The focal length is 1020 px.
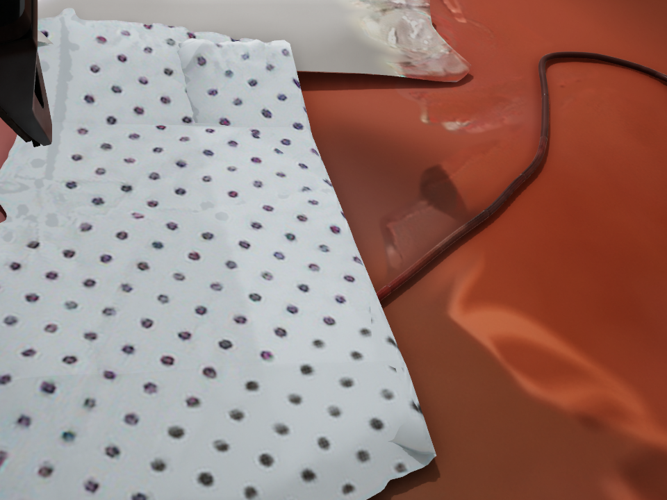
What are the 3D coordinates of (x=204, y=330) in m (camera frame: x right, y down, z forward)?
(-0.067, 0.042, 0.532)

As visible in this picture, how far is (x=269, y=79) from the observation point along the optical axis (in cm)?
71.0

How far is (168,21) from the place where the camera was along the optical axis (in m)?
0.728

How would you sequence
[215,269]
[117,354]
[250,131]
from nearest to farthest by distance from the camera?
[117,354] < [215,269] < [250,131]

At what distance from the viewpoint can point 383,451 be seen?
51.4 cm

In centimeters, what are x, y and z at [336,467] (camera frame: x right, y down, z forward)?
(0.2, 10.6, 49.9)

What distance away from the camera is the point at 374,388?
536mm

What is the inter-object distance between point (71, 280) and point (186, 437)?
0.117m

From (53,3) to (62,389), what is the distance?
0.334 m

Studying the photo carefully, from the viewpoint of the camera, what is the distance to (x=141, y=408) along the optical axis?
490 millimetres

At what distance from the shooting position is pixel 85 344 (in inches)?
20.08

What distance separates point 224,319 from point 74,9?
0.293 m

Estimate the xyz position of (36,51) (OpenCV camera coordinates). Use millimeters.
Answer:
(-81, -54, 278)

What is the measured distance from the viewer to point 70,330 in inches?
20.30

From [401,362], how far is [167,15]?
32.9 cm

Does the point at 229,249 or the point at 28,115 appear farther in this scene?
the point at 229,249

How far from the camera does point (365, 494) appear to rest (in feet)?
1.633

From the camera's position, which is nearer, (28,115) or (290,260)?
(28,115)

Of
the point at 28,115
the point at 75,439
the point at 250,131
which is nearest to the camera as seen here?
the point at 28,115

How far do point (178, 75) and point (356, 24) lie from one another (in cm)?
16.2

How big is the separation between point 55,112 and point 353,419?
281 mm

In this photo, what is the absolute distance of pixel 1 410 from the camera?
47.4 centimetres

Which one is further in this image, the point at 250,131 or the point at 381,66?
the point at 381,66
